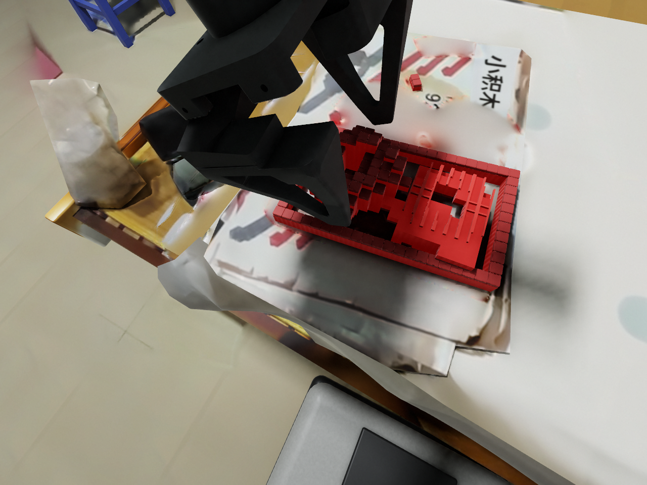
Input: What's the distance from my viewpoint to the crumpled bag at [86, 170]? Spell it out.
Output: Fifty-six centimetres
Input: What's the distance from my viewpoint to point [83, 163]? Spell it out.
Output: Fifty-five centimetres
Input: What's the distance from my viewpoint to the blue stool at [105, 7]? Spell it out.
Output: One hundred thirty-seven centimetres
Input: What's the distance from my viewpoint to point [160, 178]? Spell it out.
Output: Sixty-three centimetres
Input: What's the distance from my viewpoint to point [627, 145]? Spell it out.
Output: Twenty-two centimetres
